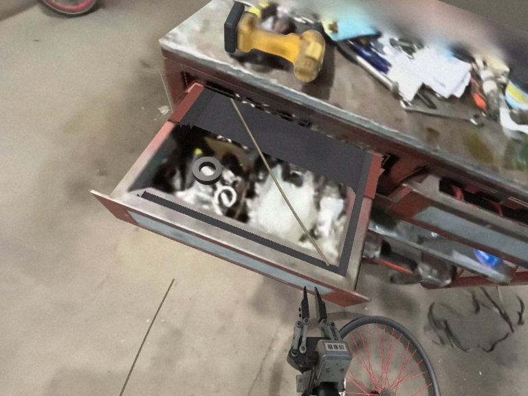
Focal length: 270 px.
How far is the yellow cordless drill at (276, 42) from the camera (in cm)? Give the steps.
Actual span ~ 19.2 cm
Edge pixels: (224, 22), (323, 61)
Span in the image = sqrt((323 - 224)**2 + (61 - 22)**2) = 106 px
Depth = focal length * actual span / span in the image = 270 * 19.2 / 106 = 48.9 cm
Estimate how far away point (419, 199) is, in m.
0.59
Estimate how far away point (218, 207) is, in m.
0.54
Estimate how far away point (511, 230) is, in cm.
57.8
